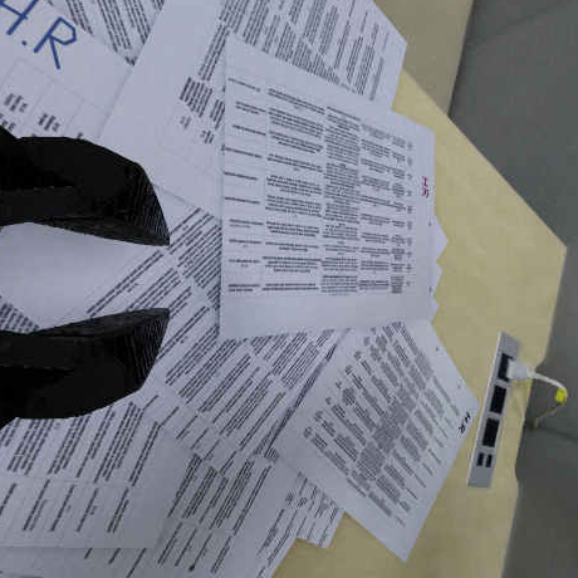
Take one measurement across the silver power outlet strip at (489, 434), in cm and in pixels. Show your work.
Actual span ≈ 21.1 cm
Edge pixels: (478, 487), (512, 336)
Span in the image = √((512 − 478)² + (487 − 336)²) = 155 px
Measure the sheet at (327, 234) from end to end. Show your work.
Actual span ≈ 20.7 cm
Edge pixels: (325, 330), (331, 83)
Span in the image = √((331 − 325)² + (330 − 83)²) = 247 px
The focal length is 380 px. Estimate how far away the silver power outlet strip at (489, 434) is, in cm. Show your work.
Depth = focal length × actual span / span in the image = 380 × 21.1 / 155 = 51.7 cm
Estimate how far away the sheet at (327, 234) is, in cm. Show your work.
Depth = focal length × actual span / span in the image = 380 × 20.7 / 247 = 31.8 cm
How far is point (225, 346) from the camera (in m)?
0.273
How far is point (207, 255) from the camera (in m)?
0.262
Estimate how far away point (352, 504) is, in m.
0.367
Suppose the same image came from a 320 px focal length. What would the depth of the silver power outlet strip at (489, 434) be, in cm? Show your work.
Depth = focal length × actual span / span in the image = 320 × 21.1 / 155 = 43.6 cm
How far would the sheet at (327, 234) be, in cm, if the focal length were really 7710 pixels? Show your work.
Depth = focal length × actual span / span in the image = 7710 × 20.7 / 247 = 646.1 cm
